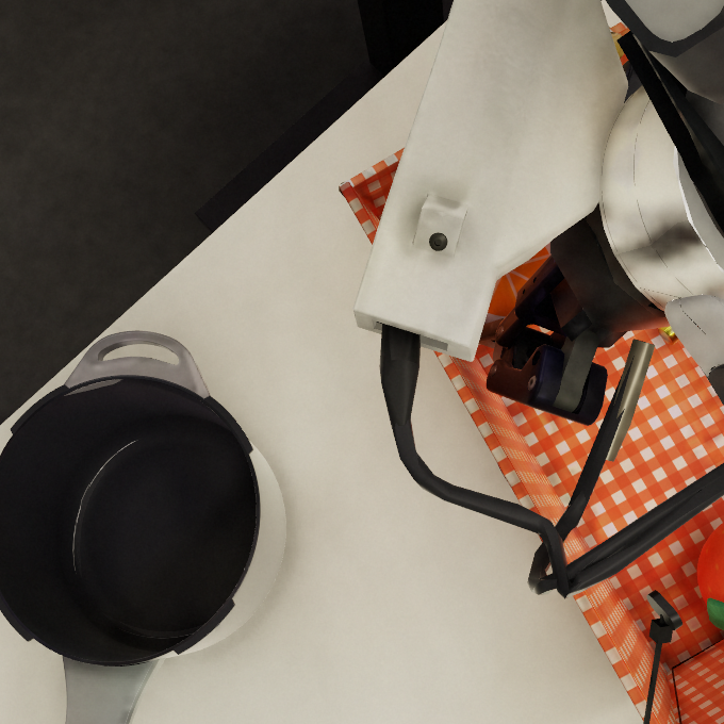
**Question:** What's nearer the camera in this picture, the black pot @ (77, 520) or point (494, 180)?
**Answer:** point (494, 180)

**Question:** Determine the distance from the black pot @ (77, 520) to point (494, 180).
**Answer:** 303 millimetres

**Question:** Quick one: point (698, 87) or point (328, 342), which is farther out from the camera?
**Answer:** point (328, 342)

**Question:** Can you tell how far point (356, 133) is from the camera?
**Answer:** 581 millimetres

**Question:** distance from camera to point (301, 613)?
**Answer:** 528 millimetres

